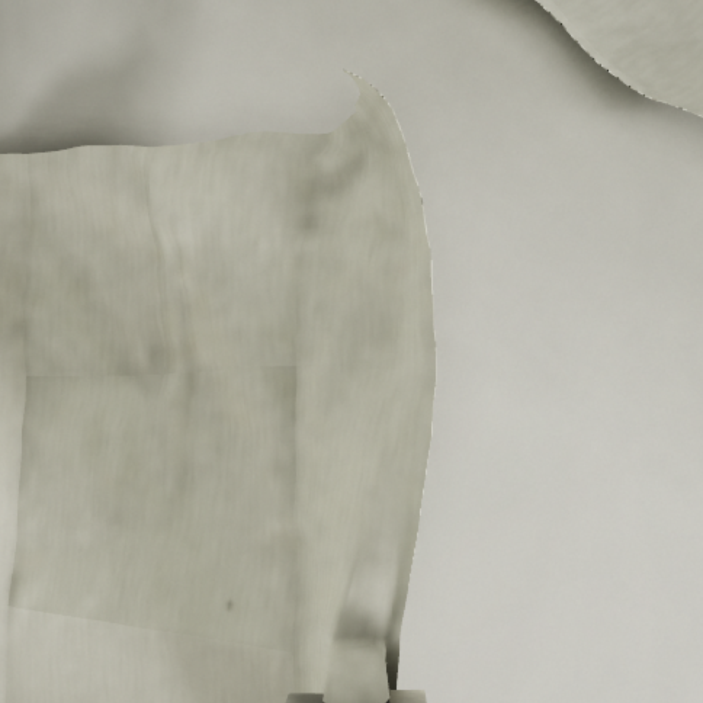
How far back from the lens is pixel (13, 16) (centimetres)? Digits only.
24.1
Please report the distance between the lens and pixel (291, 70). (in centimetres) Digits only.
23.9
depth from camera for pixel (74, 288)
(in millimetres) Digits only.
227
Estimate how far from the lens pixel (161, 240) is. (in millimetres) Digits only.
207
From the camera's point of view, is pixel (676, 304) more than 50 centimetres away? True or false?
False.
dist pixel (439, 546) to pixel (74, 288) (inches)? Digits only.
3.8
